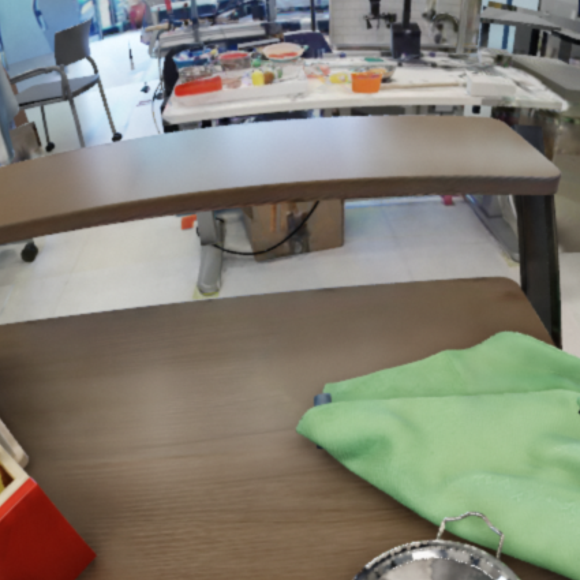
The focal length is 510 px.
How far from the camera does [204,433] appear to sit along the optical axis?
340 mm

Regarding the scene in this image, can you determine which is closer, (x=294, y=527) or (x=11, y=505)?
(x=11, y=505)

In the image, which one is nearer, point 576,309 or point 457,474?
point 457,474

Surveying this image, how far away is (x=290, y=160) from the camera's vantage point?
0.376 m

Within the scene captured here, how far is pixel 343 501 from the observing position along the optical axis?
0.288 meters

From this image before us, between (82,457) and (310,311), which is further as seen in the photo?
(310,311)

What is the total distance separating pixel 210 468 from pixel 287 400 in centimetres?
7.5

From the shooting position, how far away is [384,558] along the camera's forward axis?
223 millimetres

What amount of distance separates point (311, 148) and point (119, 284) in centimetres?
150.1

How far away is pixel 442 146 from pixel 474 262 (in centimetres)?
142.5

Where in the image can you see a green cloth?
(557, 426)

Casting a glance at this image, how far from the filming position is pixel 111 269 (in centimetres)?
184.3

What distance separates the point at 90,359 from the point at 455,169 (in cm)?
32.5

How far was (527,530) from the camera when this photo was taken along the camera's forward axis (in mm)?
240

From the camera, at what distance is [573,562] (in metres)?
0.218

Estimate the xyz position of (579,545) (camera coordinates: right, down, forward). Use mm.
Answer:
(157, 137, 223)

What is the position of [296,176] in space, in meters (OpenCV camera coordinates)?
(0.004, -0.078, 0.349)

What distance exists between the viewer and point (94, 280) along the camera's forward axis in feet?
5.895
